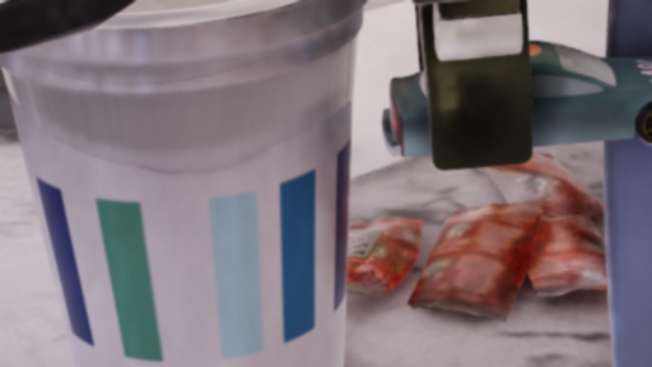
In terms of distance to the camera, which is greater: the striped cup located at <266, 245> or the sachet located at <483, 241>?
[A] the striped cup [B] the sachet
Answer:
B
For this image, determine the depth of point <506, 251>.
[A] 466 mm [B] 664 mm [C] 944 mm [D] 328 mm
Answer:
A
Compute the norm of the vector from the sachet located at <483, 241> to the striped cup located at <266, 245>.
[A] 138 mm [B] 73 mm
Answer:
A
